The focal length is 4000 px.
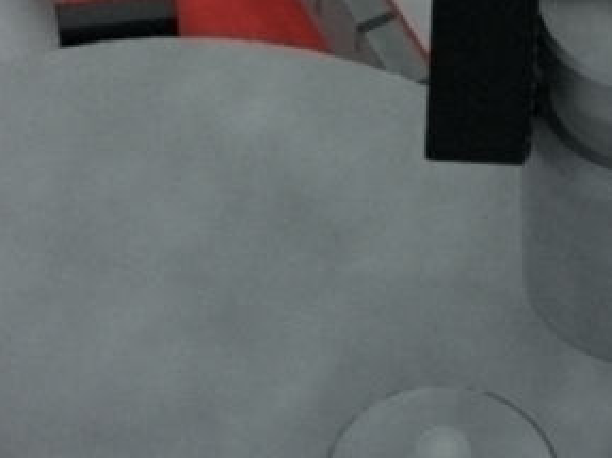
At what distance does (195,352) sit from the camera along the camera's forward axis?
1.219 feet

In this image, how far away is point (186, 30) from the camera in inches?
20.45

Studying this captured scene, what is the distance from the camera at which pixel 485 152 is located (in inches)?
12.71

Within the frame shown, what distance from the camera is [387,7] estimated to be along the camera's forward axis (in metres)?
0.469

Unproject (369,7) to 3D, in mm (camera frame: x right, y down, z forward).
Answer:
(8, -26, 469)

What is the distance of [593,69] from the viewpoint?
1.048ft

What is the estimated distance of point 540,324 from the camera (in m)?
0.373

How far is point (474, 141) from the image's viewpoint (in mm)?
323

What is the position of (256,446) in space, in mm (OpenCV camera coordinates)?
(-4, 20, 366)

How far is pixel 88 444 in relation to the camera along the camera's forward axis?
14.42 inches

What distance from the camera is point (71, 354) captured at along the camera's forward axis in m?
0.372
